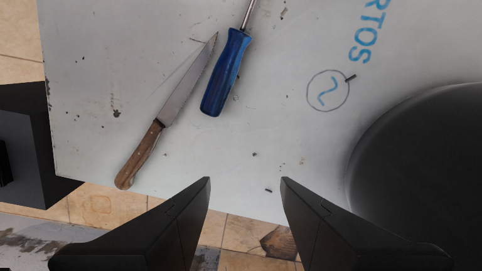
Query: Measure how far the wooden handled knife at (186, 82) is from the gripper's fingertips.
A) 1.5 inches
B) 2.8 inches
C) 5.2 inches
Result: C) 5.2 inches
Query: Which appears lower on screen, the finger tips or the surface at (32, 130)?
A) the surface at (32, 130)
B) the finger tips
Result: B) the finger tips
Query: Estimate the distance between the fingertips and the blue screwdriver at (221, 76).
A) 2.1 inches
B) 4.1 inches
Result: B) 4.1 inches
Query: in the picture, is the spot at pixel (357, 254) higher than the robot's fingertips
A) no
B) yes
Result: A) no
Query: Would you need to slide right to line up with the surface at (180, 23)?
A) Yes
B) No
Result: B) No
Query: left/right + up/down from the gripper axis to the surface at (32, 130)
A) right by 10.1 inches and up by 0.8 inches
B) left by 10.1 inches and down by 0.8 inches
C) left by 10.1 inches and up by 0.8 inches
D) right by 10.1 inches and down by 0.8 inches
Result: B) left by 10.1 inches and down by 0.8 inches
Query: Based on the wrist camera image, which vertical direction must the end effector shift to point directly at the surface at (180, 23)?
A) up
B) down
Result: A) up
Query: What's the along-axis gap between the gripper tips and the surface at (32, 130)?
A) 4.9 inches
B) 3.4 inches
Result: A) 4.9 inches
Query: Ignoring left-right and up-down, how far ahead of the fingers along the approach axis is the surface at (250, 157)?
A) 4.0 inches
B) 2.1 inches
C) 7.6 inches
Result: A) 4.0 inches
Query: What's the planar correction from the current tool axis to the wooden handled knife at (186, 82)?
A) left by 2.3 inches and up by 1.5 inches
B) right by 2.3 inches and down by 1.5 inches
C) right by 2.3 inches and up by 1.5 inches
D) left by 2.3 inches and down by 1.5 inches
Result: A) left by 2.3 inches and up by 1.5 inches
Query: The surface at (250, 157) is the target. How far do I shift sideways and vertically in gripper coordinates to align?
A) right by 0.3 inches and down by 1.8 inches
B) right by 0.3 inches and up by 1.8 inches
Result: A) right by 0.3 inches and down by 1.8 inches
